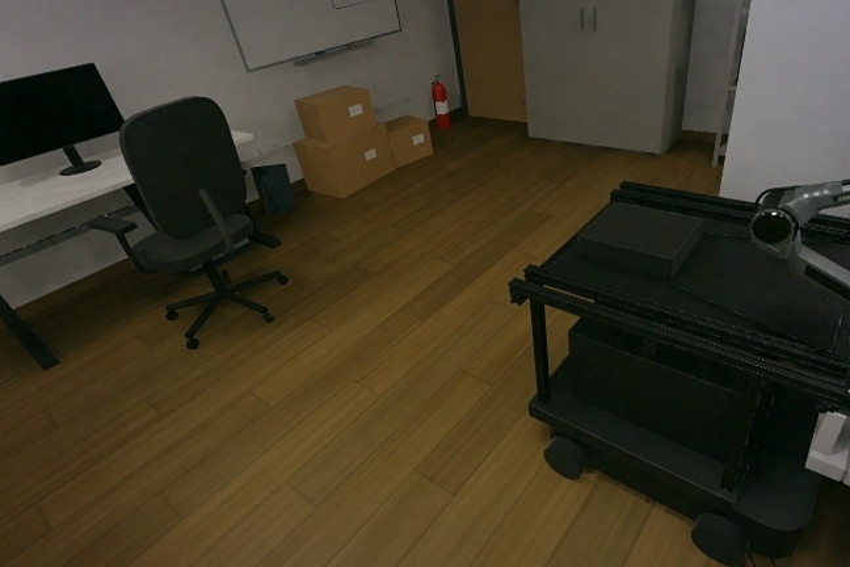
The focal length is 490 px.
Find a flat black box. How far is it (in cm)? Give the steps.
Location: (636, 243)
Edge pixels: (583, 229), (691, 251)
Apparent span = √((691 - 583)² + (251 - 229)²) = 110 px
True span ≈ 28.5 cm
Distance from the camera = focal length · true span / apparent span = 490 · 28.5 / 110 = 127.0 cm
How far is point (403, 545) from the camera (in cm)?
152.6
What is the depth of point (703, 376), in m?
1.262
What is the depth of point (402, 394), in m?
2.050
